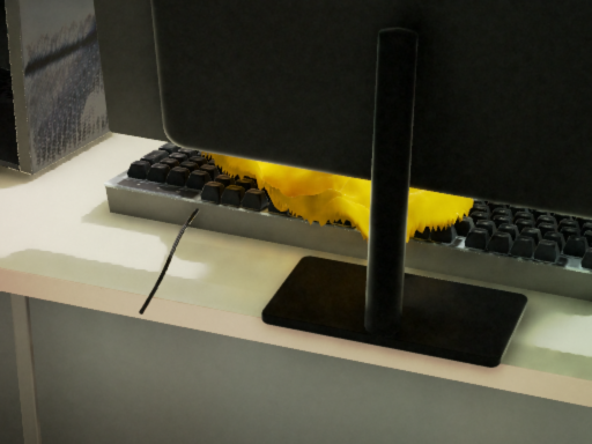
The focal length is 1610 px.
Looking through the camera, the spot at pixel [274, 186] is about 4.4ft away.
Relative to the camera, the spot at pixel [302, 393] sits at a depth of 4.2ft.
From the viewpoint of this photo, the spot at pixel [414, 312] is 4.1ft away.
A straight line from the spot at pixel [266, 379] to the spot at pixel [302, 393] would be 0.1ft long.
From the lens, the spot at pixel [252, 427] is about 4.3ft away.
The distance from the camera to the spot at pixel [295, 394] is 4.2ft.
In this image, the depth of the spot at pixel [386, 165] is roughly 3.8ft.
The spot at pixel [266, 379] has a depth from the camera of 4.2ft.
